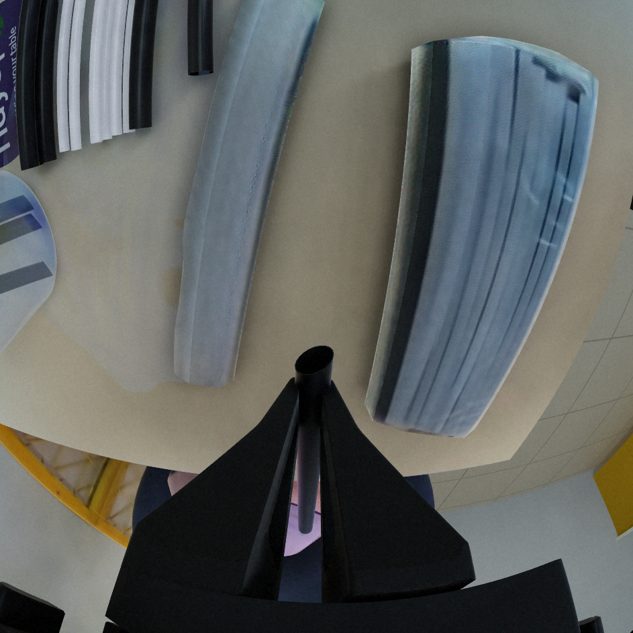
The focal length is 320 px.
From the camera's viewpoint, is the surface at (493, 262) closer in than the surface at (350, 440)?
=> Nope.
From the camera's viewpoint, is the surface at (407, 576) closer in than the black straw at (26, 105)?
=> Yep.
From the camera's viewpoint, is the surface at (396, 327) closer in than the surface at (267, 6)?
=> Nope.
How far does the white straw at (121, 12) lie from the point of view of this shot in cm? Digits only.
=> 8
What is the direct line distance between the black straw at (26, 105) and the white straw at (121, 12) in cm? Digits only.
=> 7
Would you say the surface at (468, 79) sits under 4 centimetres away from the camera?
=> Nope.
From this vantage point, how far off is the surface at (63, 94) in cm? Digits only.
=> 10
